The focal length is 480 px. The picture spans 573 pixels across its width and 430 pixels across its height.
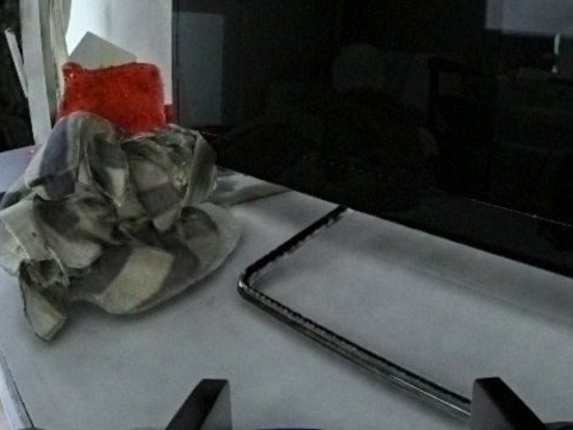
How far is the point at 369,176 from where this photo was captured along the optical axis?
33.4 centimetres

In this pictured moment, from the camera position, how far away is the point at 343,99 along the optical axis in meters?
0.337

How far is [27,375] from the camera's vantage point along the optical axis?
24.3 centimetres

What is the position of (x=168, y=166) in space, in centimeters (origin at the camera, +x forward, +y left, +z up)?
(37.9, 9.5, 3.8)

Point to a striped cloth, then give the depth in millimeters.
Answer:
(106, 237), 312 millimeters

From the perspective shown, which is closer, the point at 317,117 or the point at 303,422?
the point at 303,422

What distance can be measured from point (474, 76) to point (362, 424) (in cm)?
19.9

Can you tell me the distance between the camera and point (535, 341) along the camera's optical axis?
0.250m

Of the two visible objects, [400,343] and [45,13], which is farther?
[45,13]

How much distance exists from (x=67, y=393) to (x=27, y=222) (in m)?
0.105

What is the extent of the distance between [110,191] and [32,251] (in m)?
0.073

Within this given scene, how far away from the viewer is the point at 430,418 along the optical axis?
0.678 feet

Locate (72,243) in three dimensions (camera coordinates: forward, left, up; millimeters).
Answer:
(283, 134, -19)

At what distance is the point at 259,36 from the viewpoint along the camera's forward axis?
0.391m

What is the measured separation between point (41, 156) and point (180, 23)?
264mm

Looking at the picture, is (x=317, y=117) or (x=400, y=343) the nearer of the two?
(x=400, y=343)

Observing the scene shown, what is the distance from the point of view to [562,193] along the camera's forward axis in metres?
0.233

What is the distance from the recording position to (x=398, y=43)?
0.955ft
